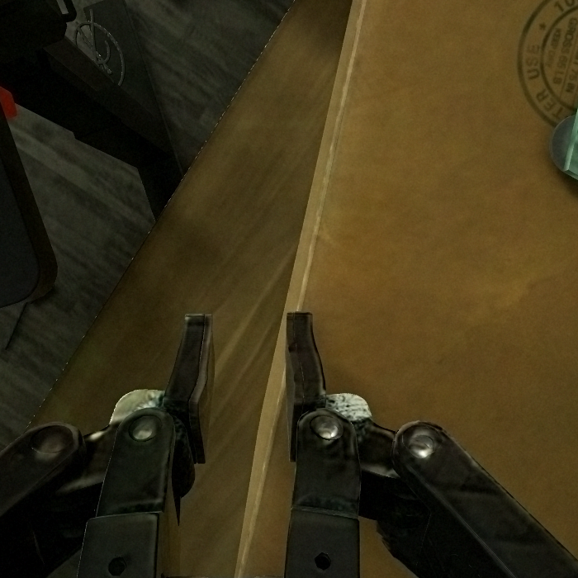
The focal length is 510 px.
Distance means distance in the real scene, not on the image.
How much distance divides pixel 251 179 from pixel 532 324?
29.3cm

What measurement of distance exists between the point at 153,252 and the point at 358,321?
29.5 centimetres

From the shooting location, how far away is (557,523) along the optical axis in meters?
0.176

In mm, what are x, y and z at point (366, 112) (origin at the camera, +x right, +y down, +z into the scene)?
(25, -57, 165)

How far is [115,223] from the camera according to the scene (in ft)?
3.719

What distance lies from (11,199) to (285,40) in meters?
0.253

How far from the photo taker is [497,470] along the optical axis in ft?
0.571

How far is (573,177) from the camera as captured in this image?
16.3 centimetres

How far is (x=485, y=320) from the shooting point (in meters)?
0.171

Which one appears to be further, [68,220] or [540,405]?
[68,220]

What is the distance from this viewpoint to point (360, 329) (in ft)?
0.559

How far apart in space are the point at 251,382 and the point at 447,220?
11.79 inches

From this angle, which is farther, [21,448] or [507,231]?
[507,231]

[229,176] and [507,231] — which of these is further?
[229,176]

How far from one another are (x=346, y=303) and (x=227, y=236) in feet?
0.885

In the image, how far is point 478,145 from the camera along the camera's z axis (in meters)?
0.166

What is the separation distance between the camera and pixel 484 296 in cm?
17.0

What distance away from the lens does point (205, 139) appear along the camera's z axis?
1115 millimetres

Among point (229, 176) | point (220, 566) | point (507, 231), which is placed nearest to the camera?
point (507, 231)

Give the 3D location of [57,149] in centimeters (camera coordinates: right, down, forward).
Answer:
(-51.7, -31.0, 112.1)

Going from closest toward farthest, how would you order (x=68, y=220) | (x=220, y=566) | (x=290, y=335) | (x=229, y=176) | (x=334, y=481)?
(x=334, y=481) < (x=290, y=335) < (x=229, y=176) < (x=220, y=566) < (x=68, y=220)

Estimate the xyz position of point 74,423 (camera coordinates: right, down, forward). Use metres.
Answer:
(-0.189, 0.119, 0.441)

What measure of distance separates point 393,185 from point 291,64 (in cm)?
28.9
